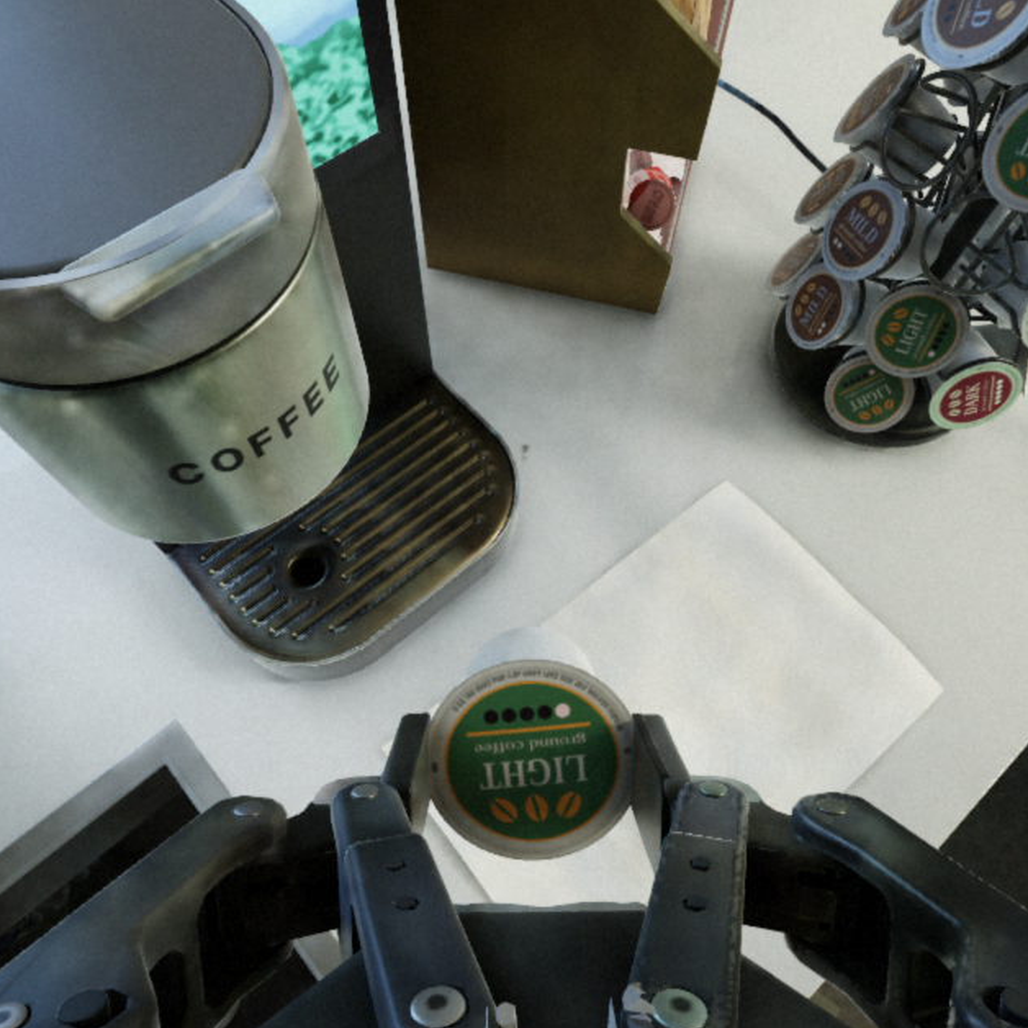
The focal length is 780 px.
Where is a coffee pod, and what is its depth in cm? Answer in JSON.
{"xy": [570, 734], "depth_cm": 17.6}
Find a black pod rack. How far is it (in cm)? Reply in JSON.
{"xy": [801, 372], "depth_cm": 53.3}
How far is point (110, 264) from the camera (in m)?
0.170
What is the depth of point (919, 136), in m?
0.405
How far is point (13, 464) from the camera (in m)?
0.525
